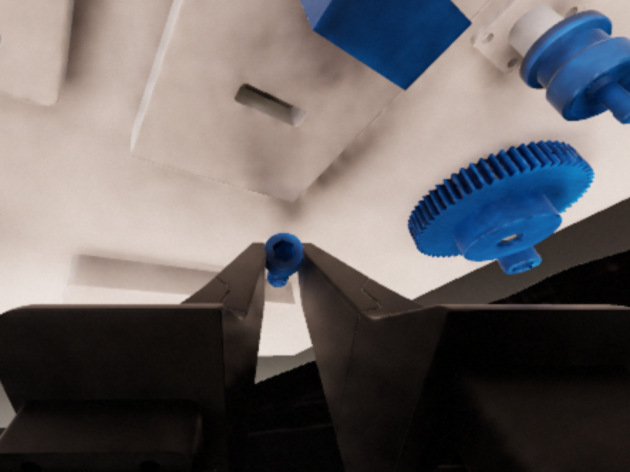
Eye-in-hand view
real distance the blue round disc near (x=502, y=201) to the surface at (x=27, y=198): 0.158 m
range offset the surface at (x=609, y=246) behind the small blue cylinder near (x=280, y=267): 0.149 m
distance camera to the surface at (x=351, y=367): 0.068 m
the blue round disc near (x=502, y=201) depth: 0.130 m
